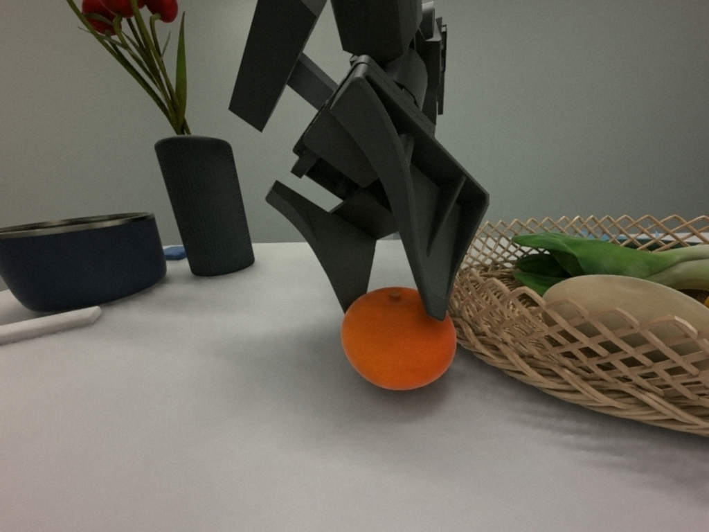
what is distance of the dark blue pot at [95, 264] to the camera
roughly 295 millimeters

Find the depth of the spot at pixel [347, 186].
roughly 196 millimeters

What is the depth value of the wicker basket at [505, 340]?
roughly 157 millimeters

How much distance separates the camera from the orange fruit at [395, 358]?
roughly 133 millimeters

I'd like the distance from the camera to the black vase at [215, 215].
roughly 360 millimeters

Estimate depth: the white bar at [50, 321].
roughly 257 millimeters

